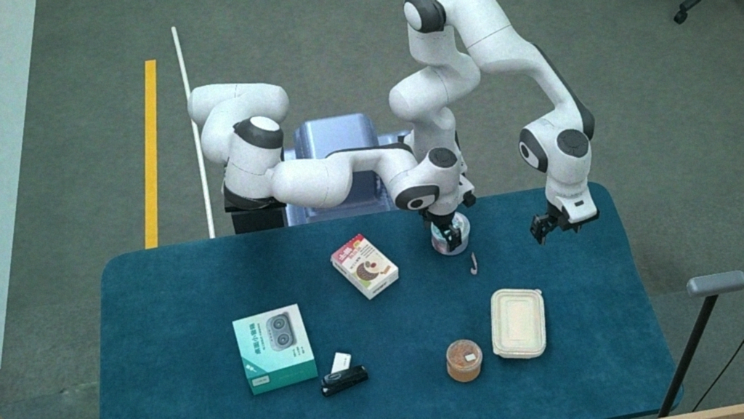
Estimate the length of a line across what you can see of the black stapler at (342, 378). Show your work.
True size ~ 11.8 cm
Opposite edges: (321, 388), (366, 369)
Size in pixels = sqrt((366 - 321)**2 + (388 - 369)**2) = 49 px
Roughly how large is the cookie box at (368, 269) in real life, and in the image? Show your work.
True size ~ 15.7 cm
Opposite edges: (343, 246), (386, 286)
Size in pixels = sqrt((386 - 343)**2 + (286 - 246)**2) = 59 px
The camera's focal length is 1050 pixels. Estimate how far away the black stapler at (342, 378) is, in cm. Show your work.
Distance = focal length * true size / size in pixels = 1050 * 11.8 / 49 = 252.9 cm
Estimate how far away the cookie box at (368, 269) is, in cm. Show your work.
Distance = focal length * true size / size in pixels = 1050 * 15.7 / 59 = 279.4 cm
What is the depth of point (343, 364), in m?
2.57
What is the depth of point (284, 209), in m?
3.03
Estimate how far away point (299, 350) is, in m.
2.52
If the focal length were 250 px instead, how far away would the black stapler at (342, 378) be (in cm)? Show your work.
Distance = focal length * true size / size in pixels = 250 * 11.8 / 49 = 60.2 cm
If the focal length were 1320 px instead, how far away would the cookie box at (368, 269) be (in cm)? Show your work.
Distance = focal length * true size / size in pixels = 1320 * 15.7 / 59 = 351.3 cm
